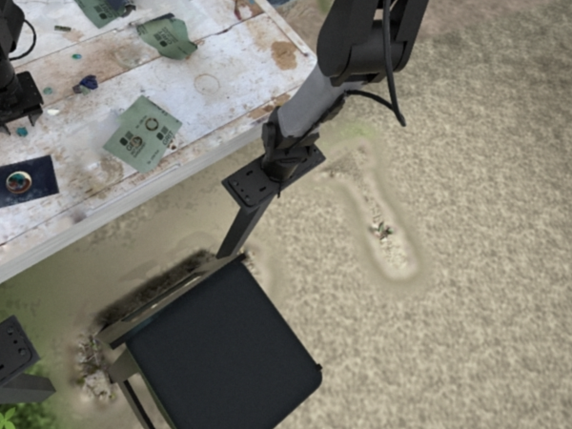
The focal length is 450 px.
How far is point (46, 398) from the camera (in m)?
1.190
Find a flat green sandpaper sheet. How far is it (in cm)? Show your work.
Position in the image: (135, 118)
Endpoints: (117, 117), (165, 150)
Span in the image = sqrt((165 - 117)^2 + (150 - 117)^2) = 58 px
Actual span: about 11.5 cm
Depth = focal length * actual span / span in the image = 450 * 11.5 / 58 = 89.2 cm
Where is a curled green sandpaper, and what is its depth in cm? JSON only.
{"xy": [174, 49], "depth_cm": 96.1}
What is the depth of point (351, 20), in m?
0.472
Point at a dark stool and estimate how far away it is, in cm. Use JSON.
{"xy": [225, 324], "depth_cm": 90.7}
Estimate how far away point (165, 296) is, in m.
1.250
